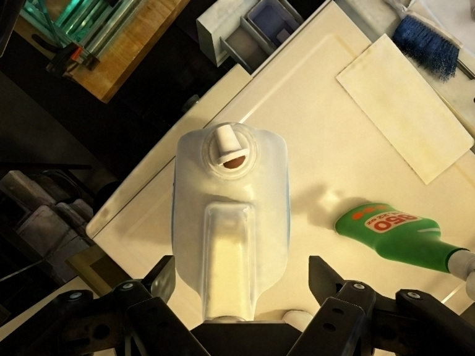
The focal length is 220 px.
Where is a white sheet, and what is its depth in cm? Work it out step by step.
Position in the image: (425, 135)
Opposite edges: (359, 55), (452, 163)
Span in pixels = sqrt((452 - 359)^2 + (163 - 55)^2) = 143 px
True span ≈ 28.7 cm
Distance = focal length * true span / span in pixels = 220 * 28.7 / 143 = 44.2 cm
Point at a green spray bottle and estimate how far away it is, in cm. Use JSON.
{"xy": [414, 236], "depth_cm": 29.5}
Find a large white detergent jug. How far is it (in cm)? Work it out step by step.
Position in the image: (217, 263)
Opposite edges: (230, 121), (230, 315)
Span in pixels = 315 - 121 = 194 px
True span ≈ 17.1 cm
Distance = focal length * true span / span in pixels = 220 * 17.1 / 194 = 19.4 cm
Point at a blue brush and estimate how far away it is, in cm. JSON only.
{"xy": [428, 35], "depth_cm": 47.8}
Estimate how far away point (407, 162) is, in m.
0.439
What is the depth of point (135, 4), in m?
0.560
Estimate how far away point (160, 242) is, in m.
0.445
